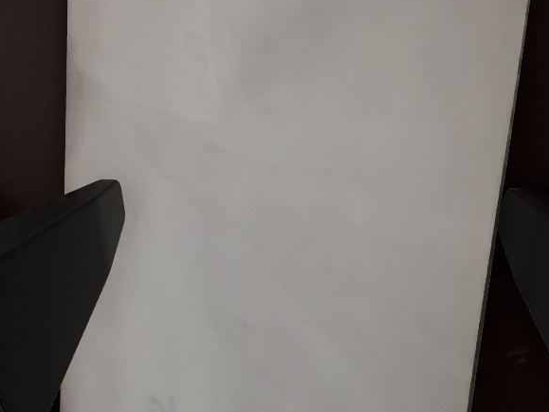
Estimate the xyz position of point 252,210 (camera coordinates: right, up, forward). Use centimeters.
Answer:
(-0.5, -0.1, 11.8)

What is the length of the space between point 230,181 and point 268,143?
0.047 feet

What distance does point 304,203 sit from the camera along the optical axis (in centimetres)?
11.1

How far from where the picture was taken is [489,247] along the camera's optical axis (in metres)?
0.091

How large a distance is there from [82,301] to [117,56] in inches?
2.92

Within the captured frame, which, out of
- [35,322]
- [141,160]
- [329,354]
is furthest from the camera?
[141,160]

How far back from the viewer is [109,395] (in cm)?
14.9

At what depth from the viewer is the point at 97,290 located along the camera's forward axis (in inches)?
3.90

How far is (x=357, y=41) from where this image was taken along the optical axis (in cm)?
10.1

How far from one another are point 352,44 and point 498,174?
3.9cm

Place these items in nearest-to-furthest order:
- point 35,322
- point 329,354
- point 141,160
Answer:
point 35,322, point 329,354, point 141,160

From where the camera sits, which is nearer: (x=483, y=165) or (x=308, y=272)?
(x=483, y=165)

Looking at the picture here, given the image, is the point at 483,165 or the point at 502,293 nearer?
the point at 483,165

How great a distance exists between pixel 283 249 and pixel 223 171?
0.082ft

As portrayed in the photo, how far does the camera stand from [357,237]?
0.105 m

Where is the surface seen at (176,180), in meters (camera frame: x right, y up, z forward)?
(-0.026, 0.007, 0.129)

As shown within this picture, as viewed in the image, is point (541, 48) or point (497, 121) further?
point (541, 48)

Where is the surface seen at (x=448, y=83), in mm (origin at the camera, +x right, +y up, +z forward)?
(33, 23, 92)

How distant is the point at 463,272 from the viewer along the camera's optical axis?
0.308 ft

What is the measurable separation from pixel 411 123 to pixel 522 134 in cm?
3.7

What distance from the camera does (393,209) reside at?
0.328ft

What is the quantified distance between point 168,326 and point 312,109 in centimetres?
7.2

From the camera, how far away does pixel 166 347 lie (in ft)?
0.446
